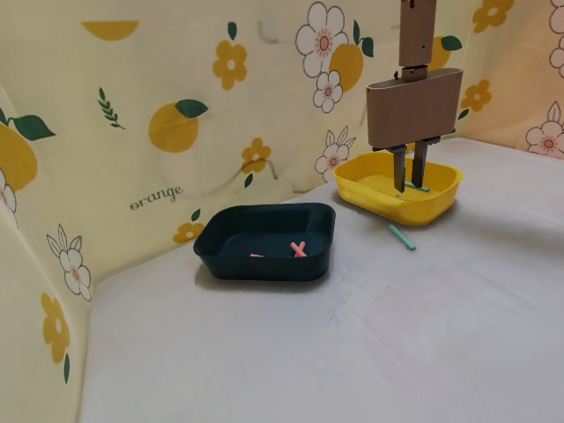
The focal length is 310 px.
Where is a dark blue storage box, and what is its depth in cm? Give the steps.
Position in the image: (314, 222)
Edges: (194, 242), (332, 242)
Size in pixels = 332 - 194 = 138 px
Actual size: about 25.3 cm
Depth = focal length * actual size / size in pixels = 310 * 25.3 / 138 = 56.8 cm
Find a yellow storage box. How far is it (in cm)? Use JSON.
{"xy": [355, 179], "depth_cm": 75.8}
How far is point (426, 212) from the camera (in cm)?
55.9
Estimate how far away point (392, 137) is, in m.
0.50
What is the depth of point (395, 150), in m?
0.52
